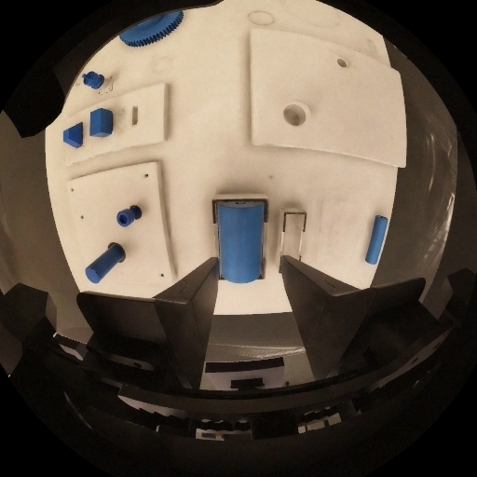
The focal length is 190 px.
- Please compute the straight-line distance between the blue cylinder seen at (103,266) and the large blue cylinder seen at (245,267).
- 11.5 centimetres
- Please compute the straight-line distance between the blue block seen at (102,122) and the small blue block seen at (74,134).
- 3.8 centimetres
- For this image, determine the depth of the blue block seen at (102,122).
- 9.5 centimetres
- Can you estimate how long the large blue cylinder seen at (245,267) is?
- 6.0 centimetres
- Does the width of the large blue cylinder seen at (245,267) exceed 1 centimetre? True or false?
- true
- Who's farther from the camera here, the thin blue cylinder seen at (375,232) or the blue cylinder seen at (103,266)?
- the thin blue cylinder
